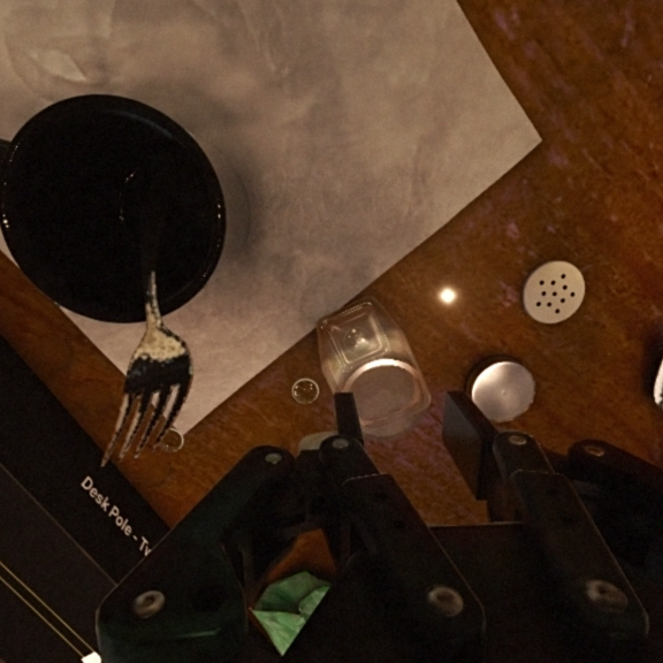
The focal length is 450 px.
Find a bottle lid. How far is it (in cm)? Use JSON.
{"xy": [485, 381], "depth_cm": 28.5}
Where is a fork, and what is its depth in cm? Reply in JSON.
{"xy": [167, 356], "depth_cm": 16.5}
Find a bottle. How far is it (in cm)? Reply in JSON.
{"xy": [382, 394], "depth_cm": 23.9}
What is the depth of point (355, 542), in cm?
9.9
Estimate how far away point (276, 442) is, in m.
0.303
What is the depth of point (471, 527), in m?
0.096
